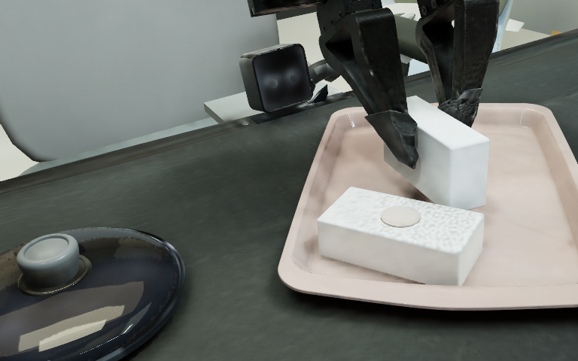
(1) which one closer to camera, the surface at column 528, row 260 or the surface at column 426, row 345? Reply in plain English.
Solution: The nearer to the camera, of the surface at column 528, row 260 and the surface at column 426, row 345, is the surface at column 426, row 345.
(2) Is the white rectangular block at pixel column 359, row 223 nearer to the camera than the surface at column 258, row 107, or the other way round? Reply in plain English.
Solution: Of the surface at column 258, row 107 and the white rectangular block at pixel column 359, row 223, nearest the camera position is the white rectangular block at pixel column 359, row 223.
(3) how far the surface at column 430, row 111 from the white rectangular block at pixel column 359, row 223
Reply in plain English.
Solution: The actual distance between the surface at column 430, row 111 and the white rectangular block at pixel column 359, row 223 is close to 78 millimeters.
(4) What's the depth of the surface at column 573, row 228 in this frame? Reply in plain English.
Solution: The camera sees the surface at column 573, row 228 at a depth of 312 millimeters.
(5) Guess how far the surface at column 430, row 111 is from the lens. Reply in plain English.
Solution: From the viewpoint of this photo, the surface at column 430, row 111 is 331 millimeters away.
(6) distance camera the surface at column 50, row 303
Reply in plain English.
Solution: The surface at column 50, row 303 lies at roughly 274 millimeters from the camera.
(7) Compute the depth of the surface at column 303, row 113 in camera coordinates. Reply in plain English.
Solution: The camera is separated from the surface at column 303, row 113 by 490 millimeters.
